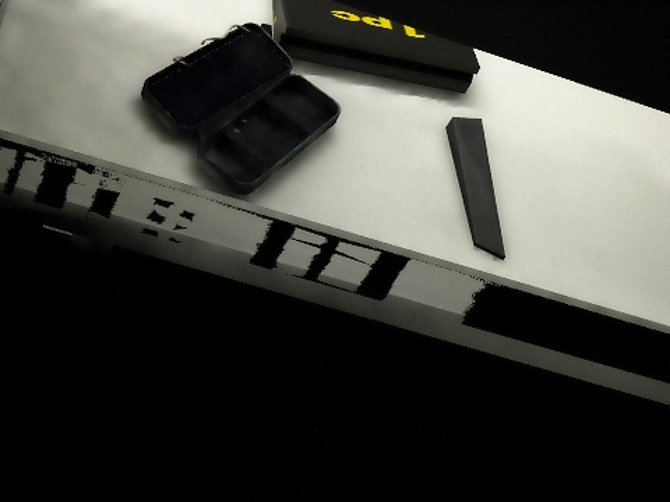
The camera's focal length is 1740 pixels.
Input: Estimate the distance from the camera to point [406, 29]. (Unit: meters)
Output: The depth of point [406, 29] is 2.6 m.
Input: How far apart are point [250, 370] and point [360, 431] in real space, point to point, in meters?
Output: The distance of point [250, 370] from point [360, 431] is about 0.2 m.
Input: Report the point-to-point distance between point [237, 388] and point [140, 29]. (Unit: meters)
Output: The distance separating point [237, 388] and point [140, 29] is roughly 0.5 m.
Input: In this picture, how far from the camera is point [140, 29], in meters?
Output: In camera coordinates, point [140, 29] has a depth of 2.4 m.
Input: If I'm looking through this camera, how far away is point [360, 431], in meters?
Output: The z-distance from the camera to point [360, 431] is 2.6 m.
